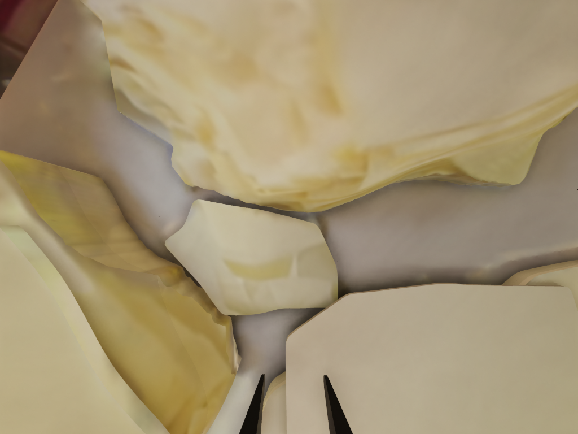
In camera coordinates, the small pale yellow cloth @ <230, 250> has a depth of 0.112 m.
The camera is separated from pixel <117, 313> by 0.089 m.
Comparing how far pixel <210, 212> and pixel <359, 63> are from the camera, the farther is pixel <210, 212>.
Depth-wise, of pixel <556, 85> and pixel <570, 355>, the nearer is pixel <556, 85>.
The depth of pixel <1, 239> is 0.073 m.
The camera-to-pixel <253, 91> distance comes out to 0.082 m.
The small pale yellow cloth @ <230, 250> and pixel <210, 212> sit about 0.027 m from each other.
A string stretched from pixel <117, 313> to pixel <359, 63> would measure 0.144 m.
